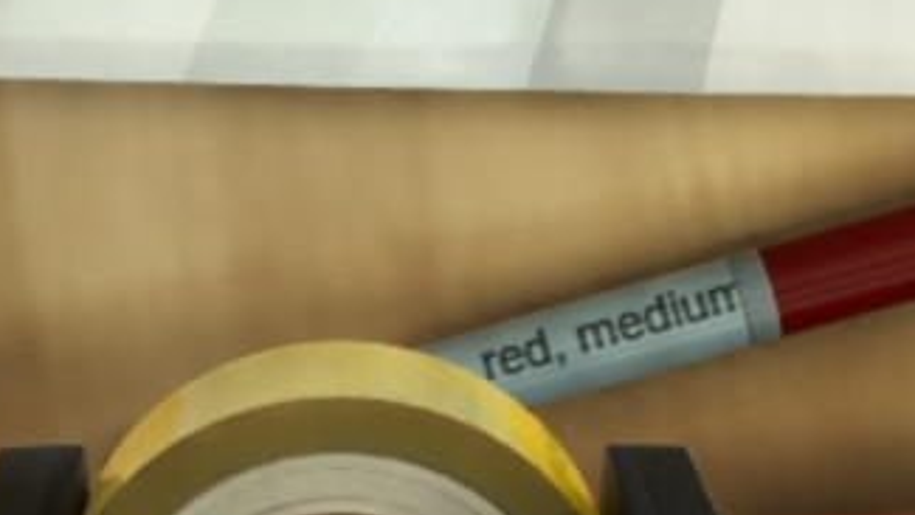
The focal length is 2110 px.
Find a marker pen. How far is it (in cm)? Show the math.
Location: (570, 336)
Endpoints: (585, 298), (611, 385)
Size in the image = sqrt((611 - 585)**2 + (385 - 298)**2) = 91 px
Real size ~ 1.1 cm
Depth = focal length * real size / size in the image = 2110 * 1.1 / 91 = 25.5 cm
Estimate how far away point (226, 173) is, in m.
0.270
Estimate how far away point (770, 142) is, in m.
0.269
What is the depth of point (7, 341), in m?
0.277
